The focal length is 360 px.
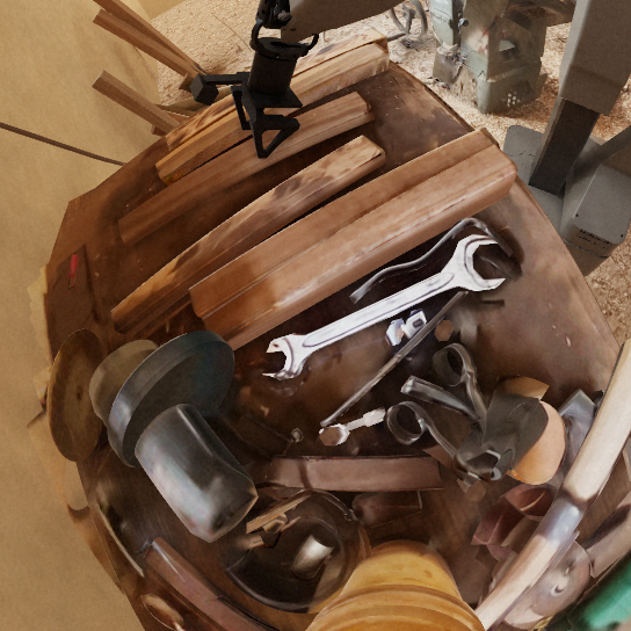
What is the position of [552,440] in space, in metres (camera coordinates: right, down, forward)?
(0.241, 0.130, 0.292)

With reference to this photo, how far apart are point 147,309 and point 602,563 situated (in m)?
0.703

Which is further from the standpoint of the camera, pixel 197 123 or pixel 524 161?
pixel 524 161

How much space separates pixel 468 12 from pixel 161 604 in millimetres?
2031

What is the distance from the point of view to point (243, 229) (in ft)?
1.503

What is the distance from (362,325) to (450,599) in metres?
0.303

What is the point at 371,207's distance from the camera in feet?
1.330

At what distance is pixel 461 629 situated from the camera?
18.4cm

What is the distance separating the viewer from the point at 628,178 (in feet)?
2.510

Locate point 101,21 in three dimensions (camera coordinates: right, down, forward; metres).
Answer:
(-1.218, -1.607, 1.234)

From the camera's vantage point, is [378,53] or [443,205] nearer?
[443,205]

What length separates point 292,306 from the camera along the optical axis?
42.0 cm

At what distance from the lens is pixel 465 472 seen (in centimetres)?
28.8

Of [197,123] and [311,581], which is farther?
[197,123]

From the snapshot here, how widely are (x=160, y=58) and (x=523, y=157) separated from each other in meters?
2.054

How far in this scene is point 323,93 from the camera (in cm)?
52.3

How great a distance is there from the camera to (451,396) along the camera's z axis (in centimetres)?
32.6
